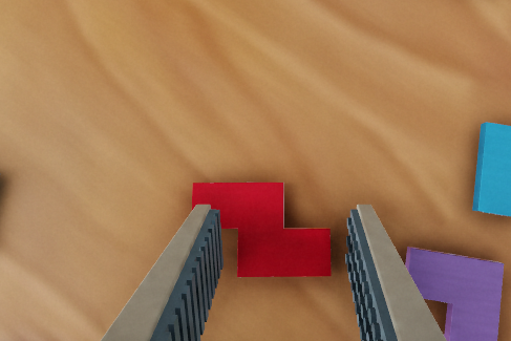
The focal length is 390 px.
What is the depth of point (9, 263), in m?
0.13
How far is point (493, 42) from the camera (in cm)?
14.0
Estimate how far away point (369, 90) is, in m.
0.14
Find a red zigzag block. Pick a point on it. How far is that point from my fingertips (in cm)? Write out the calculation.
Where the fingertips would meet: pixel (283, 236), depth ≈ 11.7 cm
Red zigzag block: pixel (257, 213), depth ≈ 12.6 cm
Ahead = object depth - fingertip depth = 12.6 - 11.7 = 0.9 cm
Right of the fingertips ≈ -0.9 cm
Down from the fingertips ≈ -0.5 cm
Total distance = √(ahead² + right² + down²) = √(0.9² + (-0.9)² + (-0.5)²) = 1.4 cm
